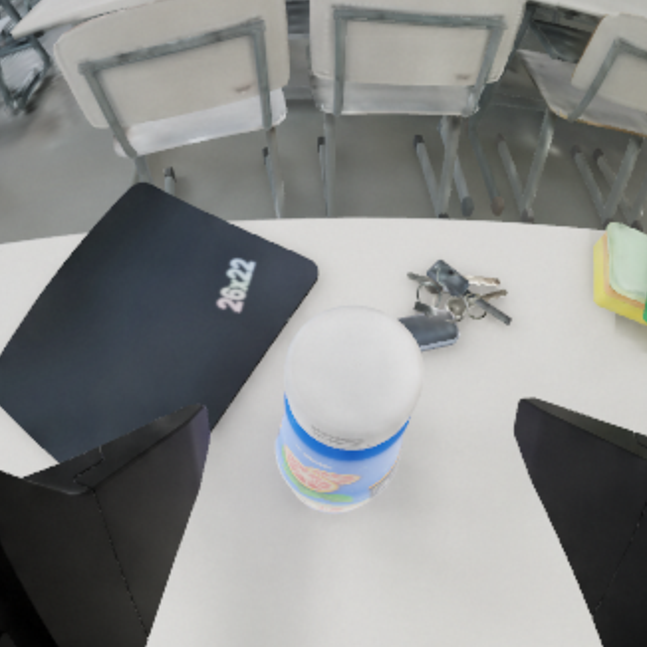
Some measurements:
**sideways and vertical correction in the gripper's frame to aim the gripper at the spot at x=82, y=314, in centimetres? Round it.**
left: 22 centimetres; down: 4 centimetres

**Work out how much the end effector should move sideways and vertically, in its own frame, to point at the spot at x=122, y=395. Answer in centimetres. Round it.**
left: 17 centimetres; down: 9 centimetres

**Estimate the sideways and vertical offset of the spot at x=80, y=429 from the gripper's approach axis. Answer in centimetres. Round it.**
left: 20 centimetres; down: 12 centimetres

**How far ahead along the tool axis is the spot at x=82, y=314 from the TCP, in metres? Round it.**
approximately 0.26 metres

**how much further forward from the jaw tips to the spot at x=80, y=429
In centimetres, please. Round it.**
approximately 19 centimetres

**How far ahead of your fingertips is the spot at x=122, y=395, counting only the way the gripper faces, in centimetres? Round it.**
approximately 21 centimetres

